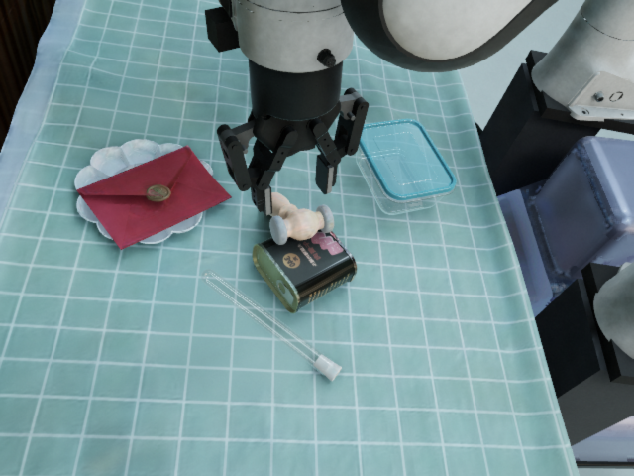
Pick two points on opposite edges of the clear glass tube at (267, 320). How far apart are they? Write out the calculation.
True size ≈ 18.9 cm
Edges: (203, 271), (328, 367)
Size in the image = √((328 - 203)² + (367 - 271)²) = 158 px
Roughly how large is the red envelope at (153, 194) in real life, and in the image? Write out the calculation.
True size ≈ 16.0 cm
Edges: (98, 220), (207, 170)
Size in the image = √((207 - 98)² + (220 - 170)²) = 120 px
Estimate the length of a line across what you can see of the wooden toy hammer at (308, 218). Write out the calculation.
True size ≈ 7.6 cm
Edges: (271, 218), (333, 218)
Size in the image = 333 - 271 = 62 px
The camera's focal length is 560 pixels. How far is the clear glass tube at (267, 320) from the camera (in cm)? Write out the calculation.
Depth = focal length × true size / size in the image = 560 × 18.9 / 158 = 67.0 cm
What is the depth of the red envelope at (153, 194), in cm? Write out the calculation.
Depth = focal length × true size / size in the image = 560 × 16.0 / 120 = 74.7 cm
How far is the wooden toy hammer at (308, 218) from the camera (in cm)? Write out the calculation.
Depth = focal length × true size / size in the image = 560 × 7.6 / 62 = 68.6 cm
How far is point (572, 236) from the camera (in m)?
0.957
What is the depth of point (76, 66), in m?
0.854
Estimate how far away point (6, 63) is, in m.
1.283
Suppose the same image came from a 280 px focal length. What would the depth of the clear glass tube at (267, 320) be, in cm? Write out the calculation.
Depth = focal length × true size / size in the image = 280 × 18.9 / 158 = 33.5 cm
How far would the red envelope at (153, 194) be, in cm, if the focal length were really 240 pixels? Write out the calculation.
Depth = focal length × true size / size in the image = 240 × 16.0 / 120 = 32.0 cm
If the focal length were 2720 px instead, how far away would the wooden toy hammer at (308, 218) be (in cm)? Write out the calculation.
Depth = focal length × true size / size in the image = 2720 × 7.6 / 62 = 333.4 cm
